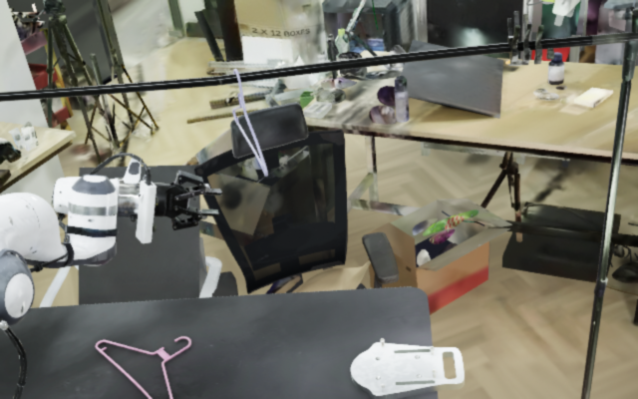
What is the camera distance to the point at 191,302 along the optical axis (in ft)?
7.37

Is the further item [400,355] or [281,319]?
[281,319]

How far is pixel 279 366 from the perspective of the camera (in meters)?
1.97

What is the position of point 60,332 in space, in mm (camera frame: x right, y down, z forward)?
(-762, 392, 2193)

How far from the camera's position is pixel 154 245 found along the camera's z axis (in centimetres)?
253.9

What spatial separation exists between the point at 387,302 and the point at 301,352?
0.30 metres

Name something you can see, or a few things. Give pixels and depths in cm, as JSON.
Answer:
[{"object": "purple hanger", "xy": [265, 170], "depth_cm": 168.7}, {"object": "silver metal plate", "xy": [388, 374], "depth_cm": 187.1}, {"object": "pink hanger", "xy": [162, 355], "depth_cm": 205.0}, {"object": "black pole", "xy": [622, 37], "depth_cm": 167.4}]

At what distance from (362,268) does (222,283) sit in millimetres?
486

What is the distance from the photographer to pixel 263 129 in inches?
95.18

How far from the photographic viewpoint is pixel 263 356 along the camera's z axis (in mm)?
2008

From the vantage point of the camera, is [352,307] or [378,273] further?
[378,273]

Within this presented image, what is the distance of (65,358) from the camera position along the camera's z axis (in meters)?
2.09

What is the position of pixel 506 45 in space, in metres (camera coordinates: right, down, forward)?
(0.429, -0.352, 1.701)

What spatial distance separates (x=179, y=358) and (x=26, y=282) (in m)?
0.93

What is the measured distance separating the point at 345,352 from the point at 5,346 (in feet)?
3.28

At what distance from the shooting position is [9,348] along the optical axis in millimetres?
2157

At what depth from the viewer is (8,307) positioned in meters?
1.13

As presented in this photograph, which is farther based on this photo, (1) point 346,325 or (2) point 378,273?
(2) point 378,273
